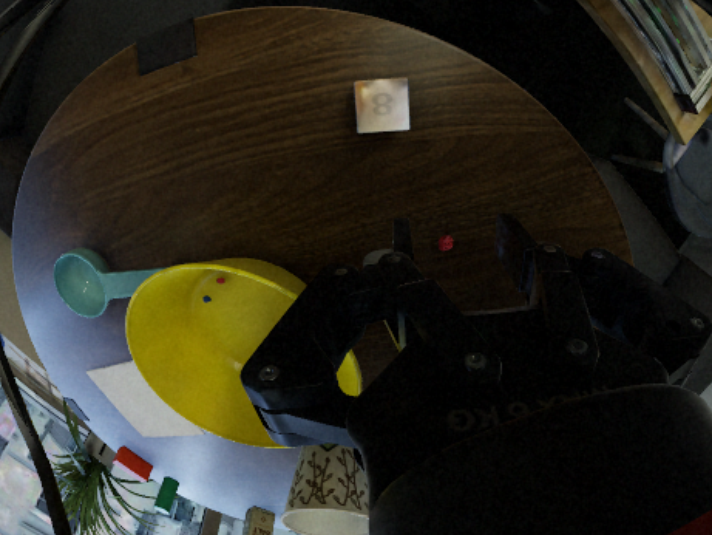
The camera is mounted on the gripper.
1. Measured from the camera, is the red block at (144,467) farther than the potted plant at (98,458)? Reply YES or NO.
NO
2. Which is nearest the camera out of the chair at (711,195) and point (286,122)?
Point (286,122)
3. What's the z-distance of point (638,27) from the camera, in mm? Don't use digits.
Two hundred eighty-nine millimetres
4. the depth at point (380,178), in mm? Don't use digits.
Two hundred twenty-two millimetres
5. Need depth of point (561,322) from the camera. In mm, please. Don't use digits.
Seventy-seven millimetres
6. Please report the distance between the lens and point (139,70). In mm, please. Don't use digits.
One hundred eighty-eight millimetres
